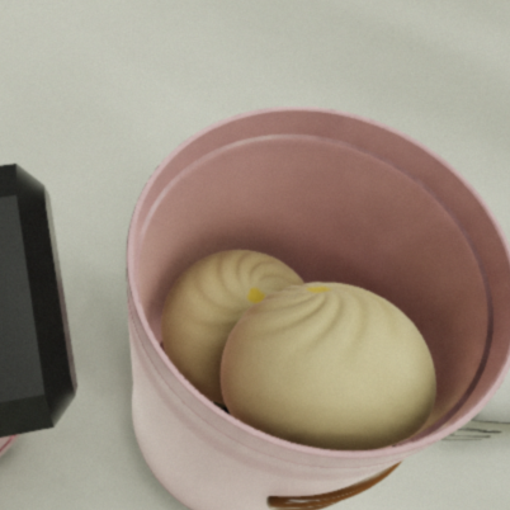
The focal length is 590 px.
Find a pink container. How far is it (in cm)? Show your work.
Location: (381, 202)
Edges: (315, 106), (333, 503)
Span in pixels = √((333 - 315)² + (503 - 106)²) = 397 px
Physical span ≈ 12.3 cm
Depth = focal length × physical span / span in pixels = 590 × 12.3 / 397 = 18.3 cm
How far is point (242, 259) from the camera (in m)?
0.22
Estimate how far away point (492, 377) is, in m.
0.14
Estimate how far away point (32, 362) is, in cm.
12.7
